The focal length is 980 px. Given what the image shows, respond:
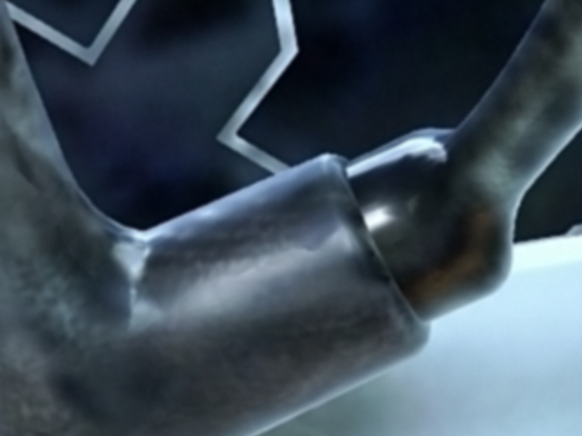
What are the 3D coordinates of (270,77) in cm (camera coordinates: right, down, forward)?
(-0.6, -3.9, 27.1)

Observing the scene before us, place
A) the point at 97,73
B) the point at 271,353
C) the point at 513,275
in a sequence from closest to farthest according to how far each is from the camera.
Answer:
the point at 271,353
the point at 97,73
the point at 513,275

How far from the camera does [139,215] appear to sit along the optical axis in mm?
289

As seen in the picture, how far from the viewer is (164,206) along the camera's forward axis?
0.945ft

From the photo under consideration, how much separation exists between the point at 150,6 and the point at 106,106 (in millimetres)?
31

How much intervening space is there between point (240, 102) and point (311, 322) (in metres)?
0.112

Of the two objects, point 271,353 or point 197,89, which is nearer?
point 271,353

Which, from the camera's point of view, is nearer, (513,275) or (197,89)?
(197,89)

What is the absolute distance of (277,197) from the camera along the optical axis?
0.603ft

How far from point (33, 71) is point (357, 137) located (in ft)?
0.304

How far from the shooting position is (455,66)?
0.899 feet

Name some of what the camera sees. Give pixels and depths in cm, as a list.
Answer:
- faucet (42, 302): 17.7 cm

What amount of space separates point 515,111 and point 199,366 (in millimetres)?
72

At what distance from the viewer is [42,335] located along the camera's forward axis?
17.8 centimetres

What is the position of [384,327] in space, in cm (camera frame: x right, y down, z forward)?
(1.7, 2.0, 17.7)

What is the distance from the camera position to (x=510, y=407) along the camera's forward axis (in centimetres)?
24.6

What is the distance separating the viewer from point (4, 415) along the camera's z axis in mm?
182

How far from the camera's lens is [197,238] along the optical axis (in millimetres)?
185
